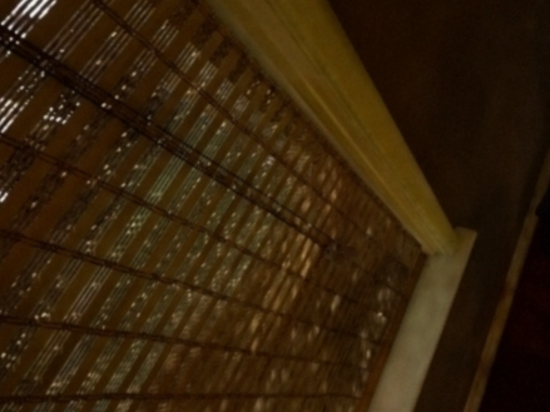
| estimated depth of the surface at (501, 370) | 111.0 cm |
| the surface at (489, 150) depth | 60.7 cm |
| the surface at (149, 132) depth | 18.7 cm |
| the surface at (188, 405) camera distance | 27.4 cm |
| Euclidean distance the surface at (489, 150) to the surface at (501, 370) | 106.3 cm |
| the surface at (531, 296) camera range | 112.8 cm |
